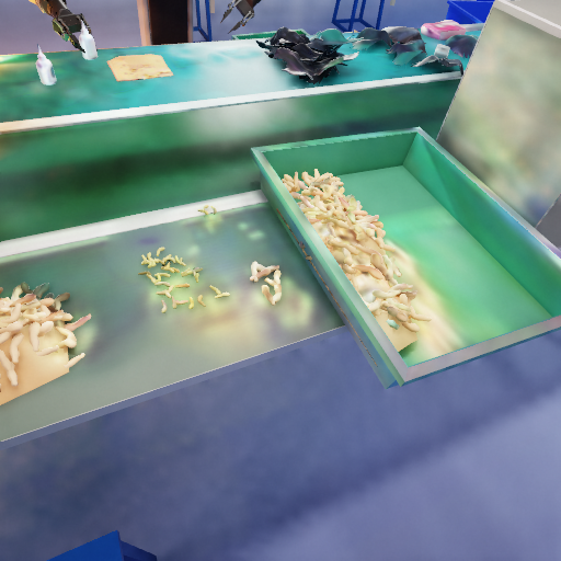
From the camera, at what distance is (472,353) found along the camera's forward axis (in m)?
0.59

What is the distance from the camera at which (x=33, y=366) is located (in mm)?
594

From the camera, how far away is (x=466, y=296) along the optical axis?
2.551 feet

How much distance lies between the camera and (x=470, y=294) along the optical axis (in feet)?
2.57

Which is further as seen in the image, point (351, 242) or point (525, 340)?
point (351, 242)

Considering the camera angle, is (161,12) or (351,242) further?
(161,12)

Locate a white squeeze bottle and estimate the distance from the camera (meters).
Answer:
[90,49], 1.158 meters

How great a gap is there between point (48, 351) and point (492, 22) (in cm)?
94.6

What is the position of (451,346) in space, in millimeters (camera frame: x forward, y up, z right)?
(700, -112, 290)

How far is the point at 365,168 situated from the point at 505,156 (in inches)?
11.97

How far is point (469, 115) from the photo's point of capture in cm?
86.2

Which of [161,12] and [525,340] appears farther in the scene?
[161,12]

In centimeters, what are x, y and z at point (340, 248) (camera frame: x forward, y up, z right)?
(75.8, 5.9, 10.9)

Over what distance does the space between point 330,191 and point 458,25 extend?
4.521ft

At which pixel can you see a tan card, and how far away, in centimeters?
[123, 66], 125.4 centimeters

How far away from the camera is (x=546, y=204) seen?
0.77 m

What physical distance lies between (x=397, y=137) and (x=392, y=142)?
0.60 inches

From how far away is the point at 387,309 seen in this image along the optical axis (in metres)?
0.66

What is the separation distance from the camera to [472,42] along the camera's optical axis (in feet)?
5.12
